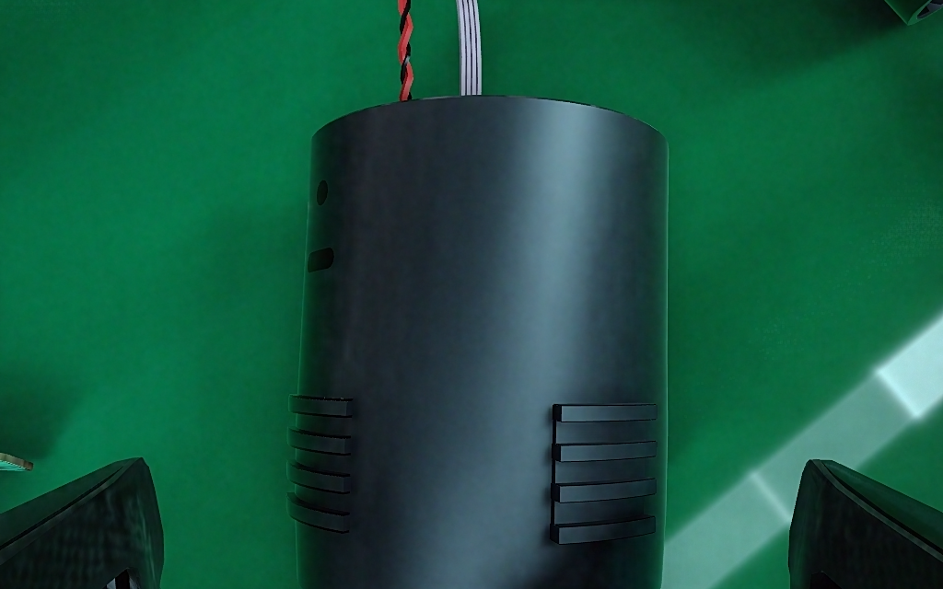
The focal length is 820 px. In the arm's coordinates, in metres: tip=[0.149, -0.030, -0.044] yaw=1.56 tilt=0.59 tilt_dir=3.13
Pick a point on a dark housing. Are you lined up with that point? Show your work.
Dark housing: at (532, 301)
Where the gripper would land: (469, 506)
Offset right in the picture ≈ 0.008 m
Offset up in the picture ≈ 0.025 m
Picture right, in the arm's axes = (cos(yaw), sin(yaw)) = (cos(1.56), sin(1.56)) = (0.011, 1.000)
Picture up, in the arm's axes = (-sin(yaw), cos(yaw)) = (-1.000, 0.011)
Move = offset right × picture right + offset up × picture up = 0.008 × (0.011, 1.000) + 0.025 × (-1.000, 0.011) = (-0.025, 0.008) m
New position = tip + move = (0.149, -0.030) + (-0.025, 0.008) = (0.124, -0.022) m
Length of the move = √((-0.025)² + 0.008²) = 0.026 m
Lined up (within 0.02 m)? 0.026 ≥ 0.02, so no
